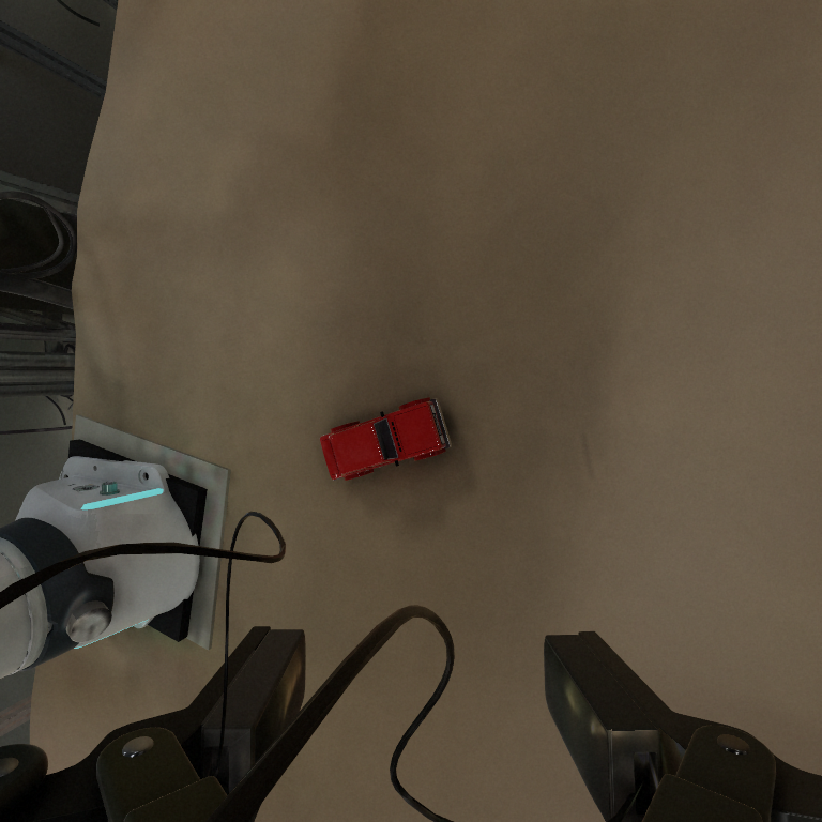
Q: in the gripper's own frame, how should the end effector translate to align with the red toy car at (x=371, y=440)?
A: left: 0.035 m, down: 0.060 m B: left: 0.035 m, up: 0.060 m C: right: 0.035 m, down: 0.060 m D: right: 0.035 m, up: 0.060 m
Answer: B
Left or right: where is point (x=274, y=398) relative to the jaws?
A: right B: left
Answer: B
The distance from the gripper fingertips to point (x=470, y=158) is what?
A: 0.115 m B: 0.356 m C: 0.065 m D: 0.202 m
Answer: B
What is the distance between the camera and point (x=511, y=716)?
A: 0.124 m B: 0.221 m C: 0.395 m D: 0.069 m
Answer: C
If we only count the gripper's forward direction, how far is the red toy car at (x=371, y=440) from the fingertips?
A: 0.228 m B: 0.103 m C: 0.153 m
Answer: A
